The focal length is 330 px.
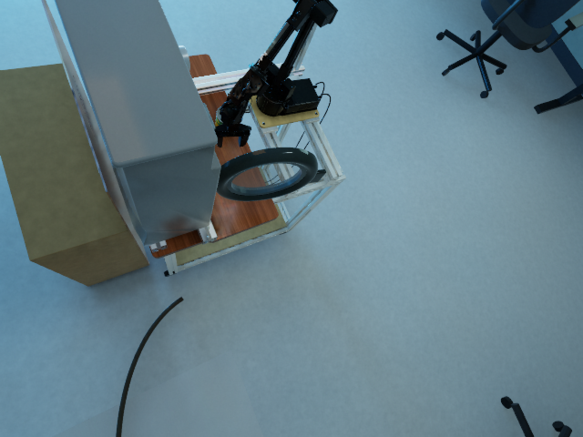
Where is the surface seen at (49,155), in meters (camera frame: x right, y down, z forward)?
(-0.733, -0.192, 1.002)

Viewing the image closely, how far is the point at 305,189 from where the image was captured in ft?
3.510

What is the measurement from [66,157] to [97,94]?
716 millimetres

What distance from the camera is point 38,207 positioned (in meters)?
0.950

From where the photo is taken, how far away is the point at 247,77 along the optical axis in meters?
0.736

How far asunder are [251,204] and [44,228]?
1.935ft

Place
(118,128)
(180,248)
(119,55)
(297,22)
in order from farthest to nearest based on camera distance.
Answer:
1. (180,248)
2. (297,22)
3. (119,55)
4. (118,128)

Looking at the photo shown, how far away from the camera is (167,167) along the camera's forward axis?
0.488 m

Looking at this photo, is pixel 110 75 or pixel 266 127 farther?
pixel 266 127

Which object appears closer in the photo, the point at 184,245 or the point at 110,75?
the point at 110,75

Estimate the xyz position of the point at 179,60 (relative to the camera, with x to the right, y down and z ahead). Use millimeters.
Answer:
(-167, -237, 495)

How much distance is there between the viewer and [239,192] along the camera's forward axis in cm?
81.2

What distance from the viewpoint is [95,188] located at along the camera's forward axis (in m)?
1.009

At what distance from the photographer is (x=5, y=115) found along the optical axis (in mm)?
1001

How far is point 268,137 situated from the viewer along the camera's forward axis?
1023mm

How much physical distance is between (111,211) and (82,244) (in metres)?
0.122

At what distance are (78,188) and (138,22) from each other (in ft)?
2.231

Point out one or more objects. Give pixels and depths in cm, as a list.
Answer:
- grey washing machine door [265,179]: 79.6 cm
